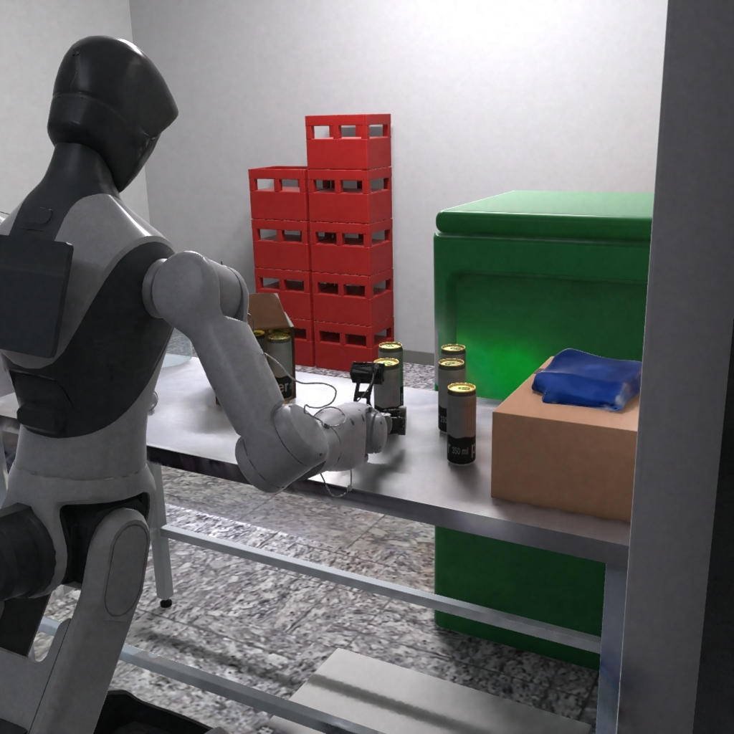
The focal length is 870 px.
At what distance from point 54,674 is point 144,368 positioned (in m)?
0.515

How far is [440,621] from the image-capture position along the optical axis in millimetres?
2626

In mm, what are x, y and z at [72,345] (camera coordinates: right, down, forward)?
(-460, -33, 1358)

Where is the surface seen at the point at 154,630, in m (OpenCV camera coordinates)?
(-0.655, 0.811, 2.676)

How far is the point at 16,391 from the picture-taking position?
57.64 inches

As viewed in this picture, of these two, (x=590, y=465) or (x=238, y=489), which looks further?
(x=238, y=489)

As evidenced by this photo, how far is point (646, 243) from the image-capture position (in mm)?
2066

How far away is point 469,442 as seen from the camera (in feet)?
5.529

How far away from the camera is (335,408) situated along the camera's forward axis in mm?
1451

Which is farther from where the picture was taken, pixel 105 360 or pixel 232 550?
pixel 232 550

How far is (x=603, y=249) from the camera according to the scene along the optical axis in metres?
2.099

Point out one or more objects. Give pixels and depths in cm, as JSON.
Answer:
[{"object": "gold topped can", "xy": [461, 419], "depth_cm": 166.8}, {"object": "blue cloth", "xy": [588, 378], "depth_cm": 157.3}]

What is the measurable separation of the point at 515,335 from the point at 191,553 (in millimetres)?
1532

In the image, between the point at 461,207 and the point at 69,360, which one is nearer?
the point at 69,360

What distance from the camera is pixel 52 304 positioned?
127.2 cm

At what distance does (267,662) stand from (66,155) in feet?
5.376

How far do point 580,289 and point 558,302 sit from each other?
7.0 cm

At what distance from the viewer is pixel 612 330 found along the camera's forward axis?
2.170m
